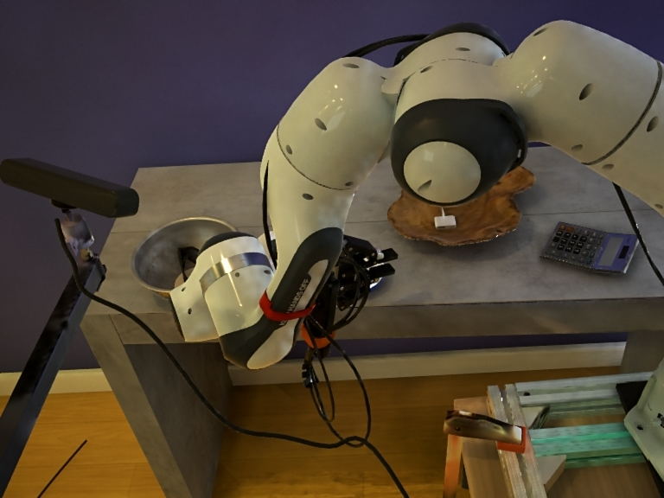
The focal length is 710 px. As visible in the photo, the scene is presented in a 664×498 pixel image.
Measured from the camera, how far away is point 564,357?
77.23 inches

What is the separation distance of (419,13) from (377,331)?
59.9cm

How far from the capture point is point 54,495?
187.2 centimetres

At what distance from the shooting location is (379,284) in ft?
4.045

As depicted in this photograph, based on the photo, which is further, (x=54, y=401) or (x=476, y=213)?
(x=54, y=401)

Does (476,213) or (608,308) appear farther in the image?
(476,213)

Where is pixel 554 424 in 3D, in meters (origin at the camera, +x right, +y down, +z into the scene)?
(0.302, 0.237, 0.967)

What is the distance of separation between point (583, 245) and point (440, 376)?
34.44 inches

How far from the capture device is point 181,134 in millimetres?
1530

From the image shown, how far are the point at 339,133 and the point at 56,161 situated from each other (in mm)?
1095

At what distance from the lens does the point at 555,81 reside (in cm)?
60.3

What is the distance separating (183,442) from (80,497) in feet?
1.465

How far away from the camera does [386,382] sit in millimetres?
2029

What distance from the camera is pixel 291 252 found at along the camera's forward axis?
77.8 cm

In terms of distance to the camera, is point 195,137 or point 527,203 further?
point 195,137

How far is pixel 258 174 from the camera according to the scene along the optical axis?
152.6cm

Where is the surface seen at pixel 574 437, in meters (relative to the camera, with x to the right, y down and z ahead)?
(0.312, 0.243, 0.917)
